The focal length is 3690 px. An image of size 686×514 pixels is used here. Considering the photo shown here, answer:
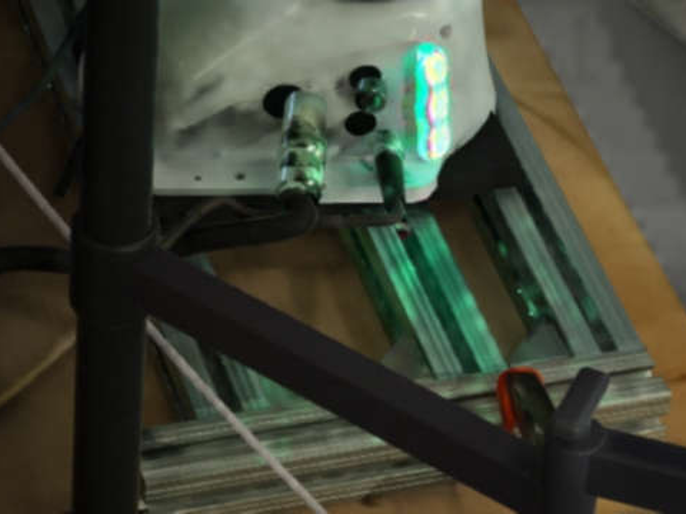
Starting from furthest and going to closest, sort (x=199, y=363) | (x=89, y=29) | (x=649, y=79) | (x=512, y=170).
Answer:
(x=649, y=79)
(x=512, y=170)
(x=199, y=363)
(x=89, y=29)

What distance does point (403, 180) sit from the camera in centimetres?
187.5

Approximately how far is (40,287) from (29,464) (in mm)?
134

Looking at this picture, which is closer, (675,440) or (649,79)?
(675,440)

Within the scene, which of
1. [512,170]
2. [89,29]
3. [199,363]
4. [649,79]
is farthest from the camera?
[649,79]

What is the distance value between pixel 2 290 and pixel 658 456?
1.685 feet

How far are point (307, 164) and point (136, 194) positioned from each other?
270 millimetres

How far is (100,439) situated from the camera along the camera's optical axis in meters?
1.679

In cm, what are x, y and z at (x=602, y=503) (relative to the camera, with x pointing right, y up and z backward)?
(12.8, -12.1, -181.9)

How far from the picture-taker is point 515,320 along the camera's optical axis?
192.0cm

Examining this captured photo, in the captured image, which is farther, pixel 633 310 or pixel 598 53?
pixel 598 53

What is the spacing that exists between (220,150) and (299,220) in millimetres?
101

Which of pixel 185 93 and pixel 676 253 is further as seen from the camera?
pixel 676 253

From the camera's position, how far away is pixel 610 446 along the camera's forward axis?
59.27 inches

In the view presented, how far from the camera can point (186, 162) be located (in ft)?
6.276

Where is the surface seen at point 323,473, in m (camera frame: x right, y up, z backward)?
(-0.009, -0.105, -1.787)

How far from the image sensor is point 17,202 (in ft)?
6.456

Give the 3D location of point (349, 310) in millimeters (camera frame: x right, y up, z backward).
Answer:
(3, -28, -1918)

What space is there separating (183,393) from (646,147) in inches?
26.22

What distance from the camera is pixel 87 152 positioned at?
1.580 m

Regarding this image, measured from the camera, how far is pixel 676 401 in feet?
6.168

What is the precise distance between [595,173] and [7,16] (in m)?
0.348

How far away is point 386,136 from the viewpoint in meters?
1.895
